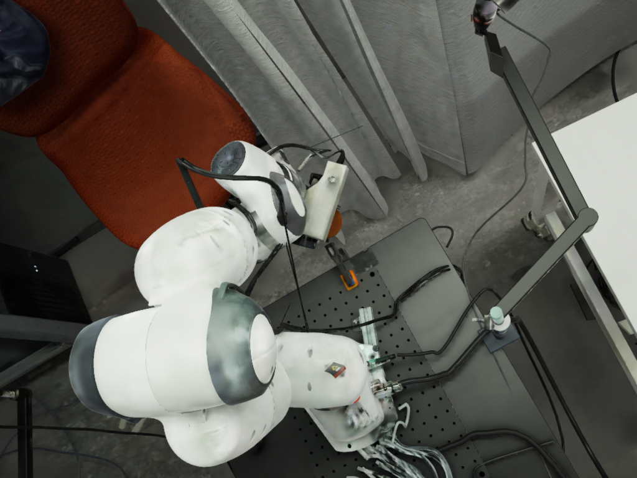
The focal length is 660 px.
### I'd like the distance from the camera to the spot at pixel column 229, row 439.
a) 271 centimetres
b) 172 centimetres
c) 110 centimetres
d) 70 centimetres
d

### What's the distance to the thick black cable @ column 467, row 354 from the camera position?
a) 228 centimetres
b) 420 centimetres
c) 124 centimetres
d) 773 centimetres
c

### How far does the camera sit from the spot at pixel column 346, row 60?
a) 303 centimetres
b) 151 centimetres
b

